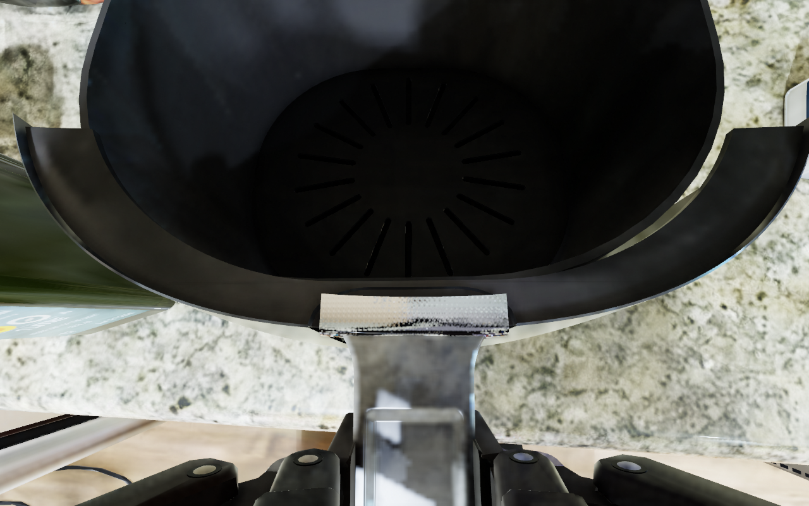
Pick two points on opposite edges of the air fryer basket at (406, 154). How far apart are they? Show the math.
Physical size ≈ 20.3 cm
Edge pixels: (254, 175), (565, 170)
Size in the image = √((565 - 254)² + (175 - 170)²) = 311 px
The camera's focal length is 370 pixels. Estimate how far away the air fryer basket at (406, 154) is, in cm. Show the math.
Depth = focal length × physical size / size in the image = 370 × 20.3 / 311 = 24.2 cm
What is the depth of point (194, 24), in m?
0.174
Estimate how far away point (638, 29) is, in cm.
16.1
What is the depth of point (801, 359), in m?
0.256
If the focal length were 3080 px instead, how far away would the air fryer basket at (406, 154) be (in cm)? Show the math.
Depth = focal length × physical size / size in the image = 3080 × 20.3 / 311 = 201.0 cm
